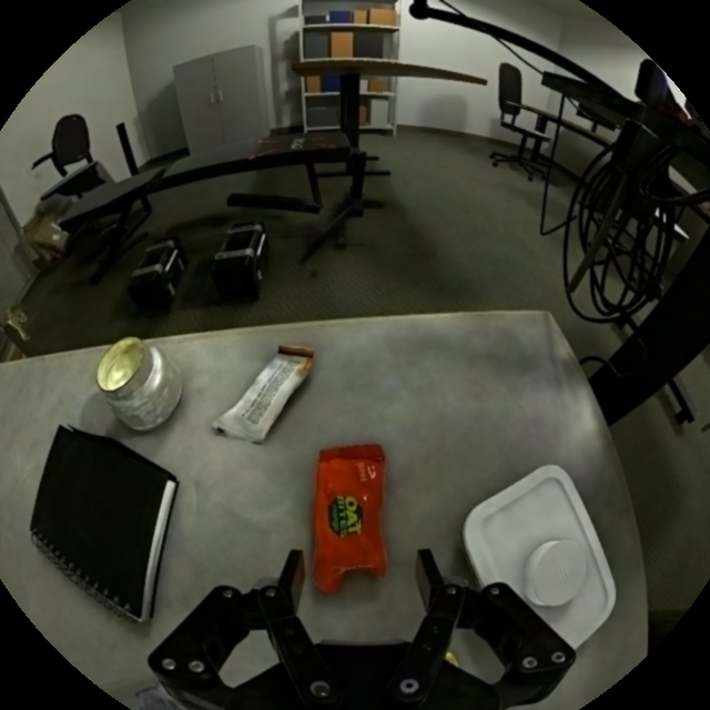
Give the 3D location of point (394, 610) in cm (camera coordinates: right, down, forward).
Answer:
(2.8, 18.3, 14.9)

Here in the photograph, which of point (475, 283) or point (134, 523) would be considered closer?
point (134, 523)

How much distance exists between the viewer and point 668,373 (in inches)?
8.62

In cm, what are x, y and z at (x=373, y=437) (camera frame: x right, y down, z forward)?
(1.5, 6.8, 23.1)

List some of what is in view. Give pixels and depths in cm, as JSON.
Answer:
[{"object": "black notebook", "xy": [124, 517], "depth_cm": 15.5}, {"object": "white packet", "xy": [274, 387], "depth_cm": 24.2}, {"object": "black equipment", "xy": [173, 261], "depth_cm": 93.8}, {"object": "orange packet", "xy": [337, 516], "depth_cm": 17.4}]

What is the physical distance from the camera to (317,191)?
3.448 feet

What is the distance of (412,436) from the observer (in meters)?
0.232

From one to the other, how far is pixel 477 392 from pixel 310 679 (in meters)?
0.255

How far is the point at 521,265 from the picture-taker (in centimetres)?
113.2

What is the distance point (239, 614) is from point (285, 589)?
0.084 feet

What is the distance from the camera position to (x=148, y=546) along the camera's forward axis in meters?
0.146

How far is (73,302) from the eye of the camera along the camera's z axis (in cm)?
100.9

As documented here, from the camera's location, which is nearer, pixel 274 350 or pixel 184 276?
pixel 274 350

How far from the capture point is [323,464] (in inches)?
7.87

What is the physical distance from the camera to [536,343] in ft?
0.960

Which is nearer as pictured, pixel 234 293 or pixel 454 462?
pixel 454 462

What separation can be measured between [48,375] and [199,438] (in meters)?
0.317

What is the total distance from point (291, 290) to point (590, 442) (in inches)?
37.63
